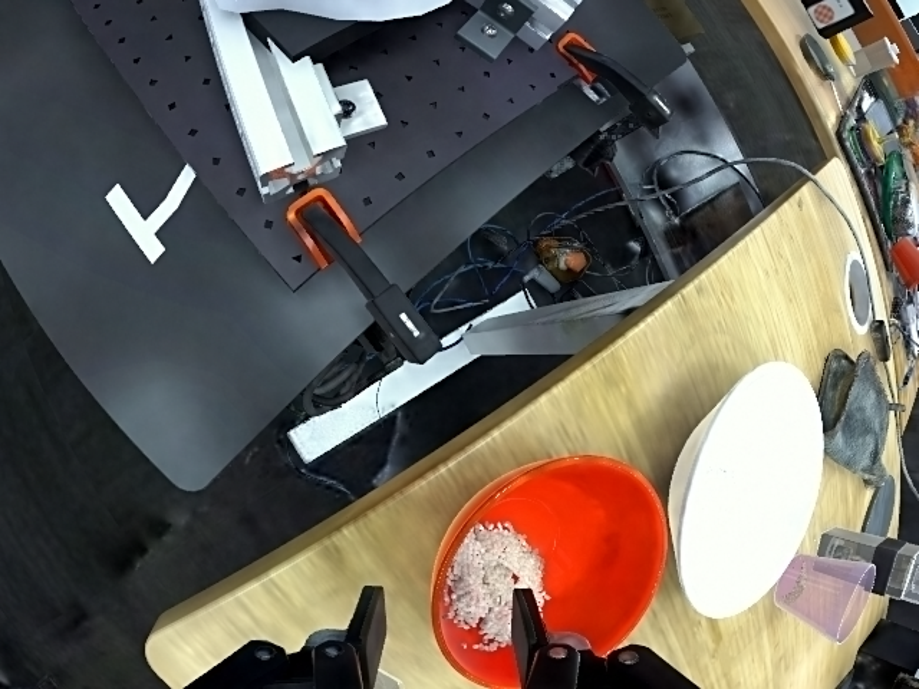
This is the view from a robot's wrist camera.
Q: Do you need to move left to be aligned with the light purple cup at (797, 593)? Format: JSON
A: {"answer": false}
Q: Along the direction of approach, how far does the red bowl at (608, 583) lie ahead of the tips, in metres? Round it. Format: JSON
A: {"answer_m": 0.05}
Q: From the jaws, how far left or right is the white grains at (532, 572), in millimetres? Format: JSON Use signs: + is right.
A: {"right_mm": 39}
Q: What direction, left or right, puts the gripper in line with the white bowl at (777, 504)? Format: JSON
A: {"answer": "right"}
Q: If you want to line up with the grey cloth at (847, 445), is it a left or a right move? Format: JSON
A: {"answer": "right"}
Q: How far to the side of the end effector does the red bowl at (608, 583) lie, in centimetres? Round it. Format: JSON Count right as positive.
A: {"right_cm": 8}
